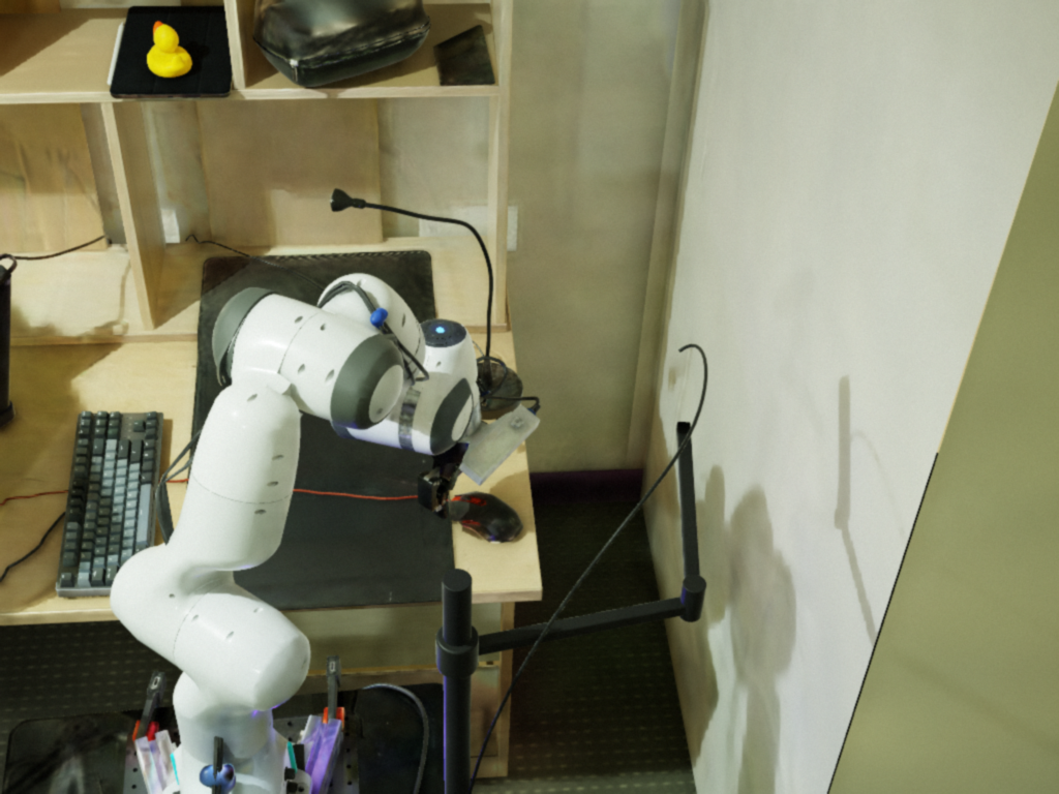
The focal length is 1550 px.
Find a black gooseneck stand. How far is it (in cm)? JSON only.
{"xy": [338, 204], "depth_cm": 216.2}
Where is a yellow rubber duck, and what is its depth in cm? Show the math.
Pixel: (171, 66)
Edges: (165, 77), (175, 33)
Apparent span = sqrt((175 - 165)^2 + (77 - 33)^2) = 45 px
Physical span ≈ 6.6 cm
Distance = focal length * physical span / apparent span = 1550 * 6.6 / 45 = 227.3 cm
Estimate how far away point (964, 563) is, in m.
1.705
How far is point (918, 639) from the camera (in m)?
1.796
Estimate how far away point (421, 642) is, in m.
2.604
